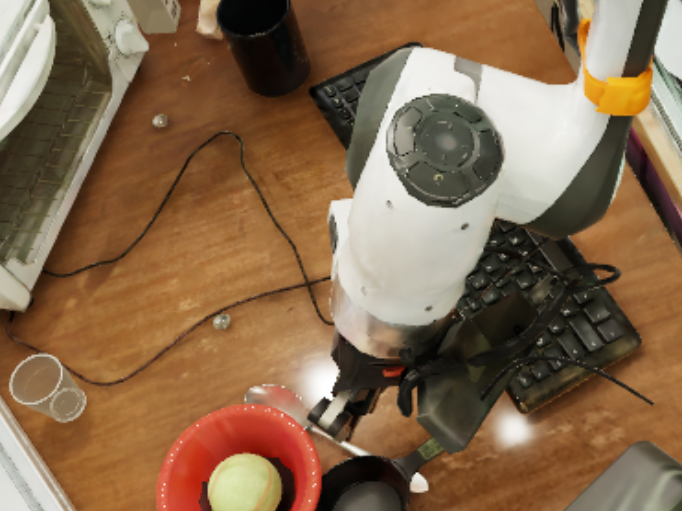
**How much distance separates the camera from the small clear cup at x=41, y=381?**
Roughly 93 cm.

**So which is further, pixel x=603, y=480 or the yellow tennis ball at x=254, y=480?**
The yellow tennis ball at x=254, y=480.

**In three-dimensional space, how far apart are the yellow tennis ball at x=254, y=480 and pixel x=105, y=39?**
I'd say 54 cm.

